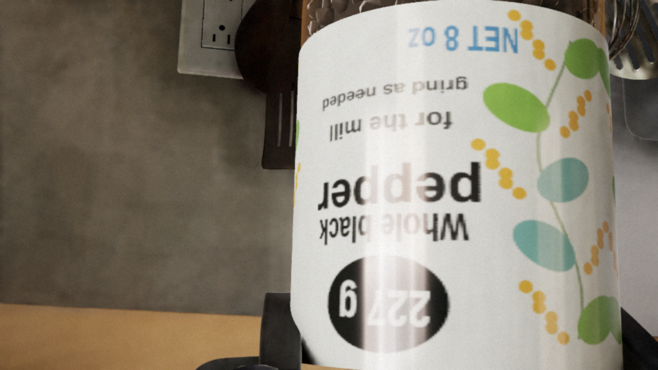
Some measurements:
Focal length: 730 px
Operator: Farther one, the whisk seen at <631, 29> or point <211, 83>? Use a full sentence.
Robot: When the whisk seen at <631, 29> and point <211, 83> are compared by camera distance, the farther is point <211, 83>.
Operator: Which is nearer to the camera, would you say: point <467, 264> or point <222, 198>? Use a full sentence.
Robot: Between point <467, 264> and point <222, 198>, the one closer to the camera is point <467, 264>.
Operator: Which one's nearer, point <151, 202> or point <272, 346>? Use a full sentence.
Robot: Point <151, 202> and point <272, 346> differ in depth, and the closer of them is point <272, 346>.
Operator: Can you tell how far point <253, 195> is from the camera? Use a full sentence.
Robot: In this image, the depth of point <253, 195> is roughly 59.8 cm.
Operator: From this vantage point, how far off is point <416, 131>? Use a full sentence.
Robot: The distance between the lens and point <416, 131> is 12.7 cm.
